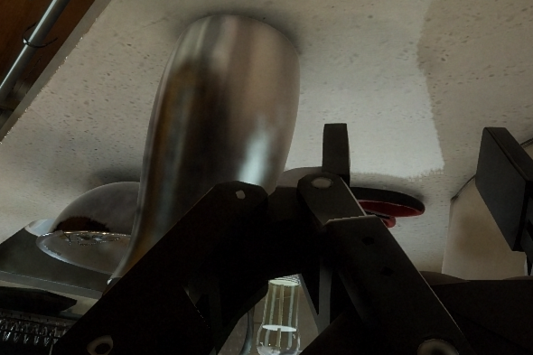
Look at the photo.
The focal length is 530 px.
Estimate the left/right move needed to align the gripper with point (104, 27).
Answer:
Left by 17cm
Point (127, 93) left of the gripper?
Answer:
Yes
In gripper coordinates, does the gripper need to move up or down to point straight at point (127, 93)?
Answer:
Down
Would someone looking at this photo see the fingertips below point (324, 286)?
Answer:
No
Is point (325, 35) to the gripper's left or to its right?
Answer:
Left
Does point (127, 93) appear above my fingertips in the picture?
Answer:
Yes
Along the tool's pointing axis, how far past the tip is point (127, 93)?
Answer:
Approx. 23cm
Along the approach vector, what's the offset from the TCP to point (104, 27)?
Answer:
Approx. 18cm
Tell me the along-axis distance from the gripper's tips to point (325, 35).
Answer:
Approx. 17cm
